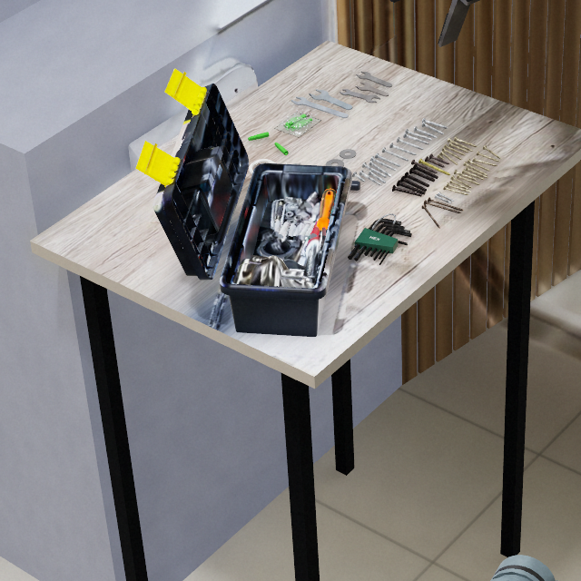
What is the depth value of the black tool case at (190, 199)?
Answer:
1.98m
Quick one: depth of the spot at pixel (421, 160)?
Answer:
2.26m
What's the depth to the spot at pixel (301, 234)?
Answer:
2.08m
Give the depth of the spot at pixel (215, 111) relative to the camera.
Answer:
2.10m
